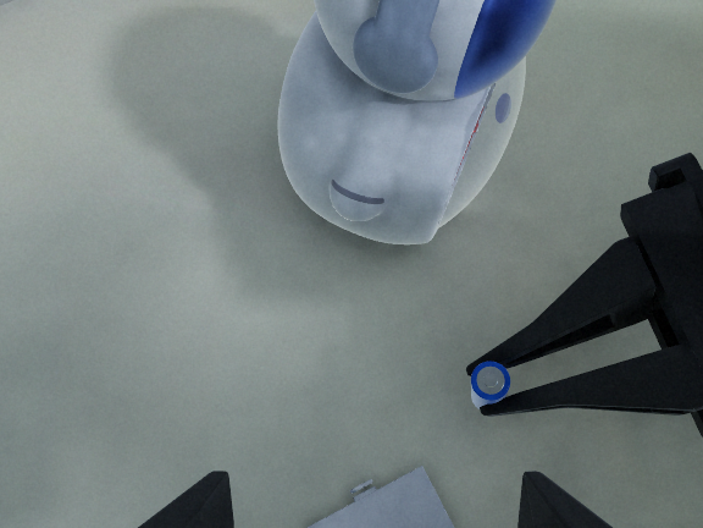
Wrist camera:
Say which is nearer to the lens: the spot at pixel <530, 505> or the blue battery located at <485, 377>.
Answer:
the spot at pixel <530, 505>
From the camera's point of view, how much farther is the spot at pixel <566, 213> than the spot at pixel <49, 482>? A rough figure will do. Say it as you would aloud.
Answer:
three inches
Could you check if the spot at pixel <31, 515> is closer to the camera than 20 inches? Return a boolean.
Answer:
true
For this photo, is the spot at pixel <1, 76> or the spot at pixel <355, 31> closer to the camera?
Answer:
the spot at pixel <355, 31>
the depth at the spot at pixel <151, 78>? A rough figure will do. Say it as you would aloud.
Answer:
fifteen inches
Report the point-to-point distance between the spot at pixel <1, 76> and the blue battery located at <485, 377>. A rough figure will do. Say it as you would aloud.
Answer:
thirteen inches
